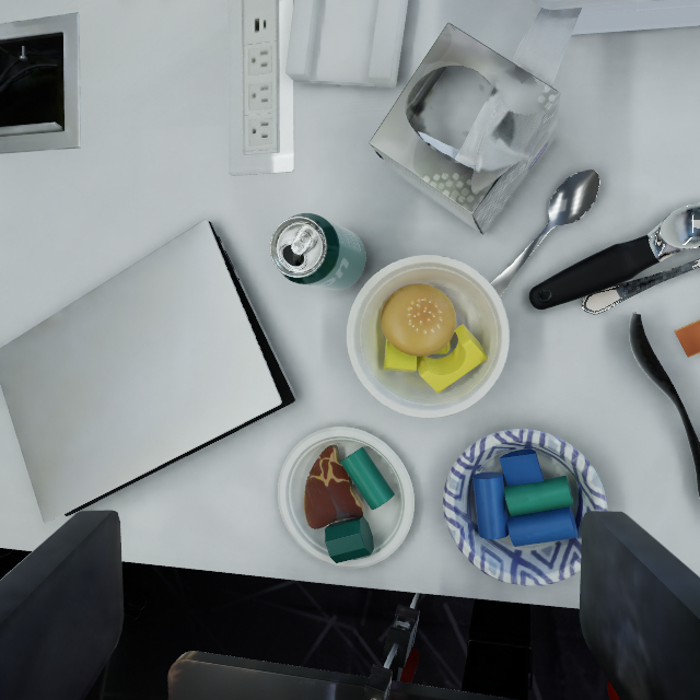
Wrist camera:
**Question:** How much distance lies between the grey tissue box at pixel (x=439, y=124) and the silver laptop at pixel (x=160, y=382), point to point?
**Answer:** Looks like 401 mm.

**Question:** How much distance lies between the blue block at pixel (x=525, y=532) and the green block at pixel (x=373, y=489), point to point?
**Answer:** Looks like 153 mm.

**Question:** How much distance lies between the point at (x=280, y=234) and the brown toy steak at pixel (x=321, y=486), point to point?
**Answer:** Looks like 277 mm.

